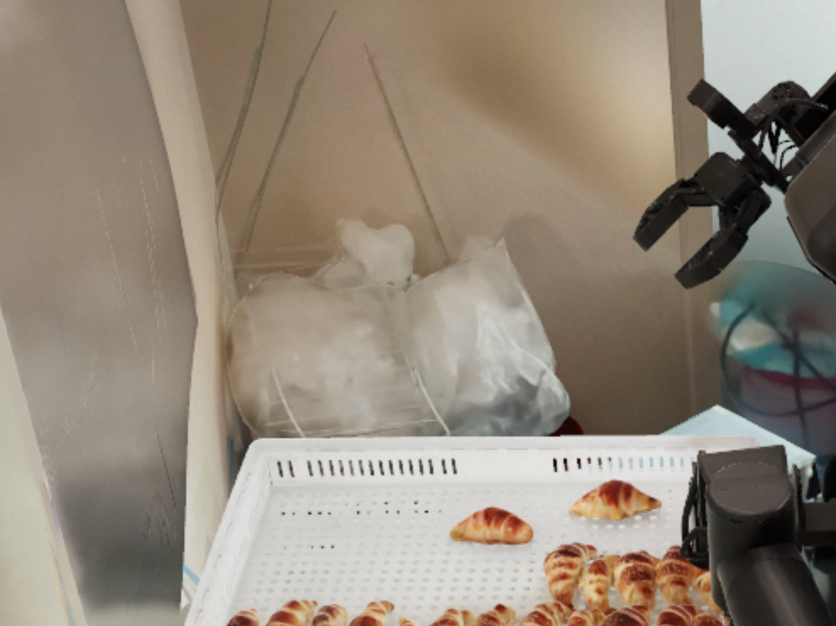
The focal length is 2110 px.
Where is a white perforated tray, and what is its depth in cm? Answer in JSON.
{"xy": [232, 535], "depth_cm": 242.5}
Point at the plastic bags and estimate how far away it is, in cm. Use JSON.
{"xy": [319, 337], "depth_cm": 346.8}
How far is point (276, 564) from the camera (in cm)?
253.5
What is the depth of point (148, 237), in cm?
283.5
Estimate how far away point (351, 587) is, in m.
2.398
